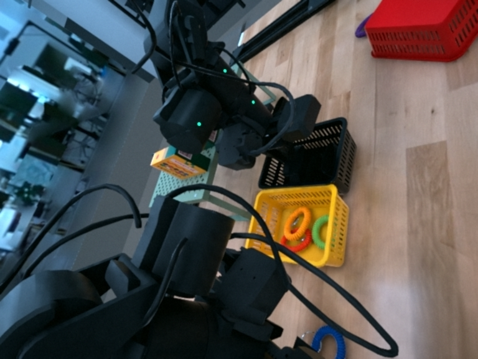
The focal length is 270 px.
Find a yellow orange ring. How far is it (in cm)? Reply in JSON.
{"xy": [289, 221], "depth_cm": 45.4}
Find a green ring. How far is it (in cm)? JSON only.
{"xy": [317, 244], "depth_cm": 40.4}
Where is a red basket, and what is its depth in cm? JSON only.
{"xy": [429, 15], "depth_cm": 36.3}
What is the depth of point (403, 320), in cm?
30.1
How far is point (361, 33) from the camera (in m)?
0.520
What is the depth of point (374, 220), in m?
0.369
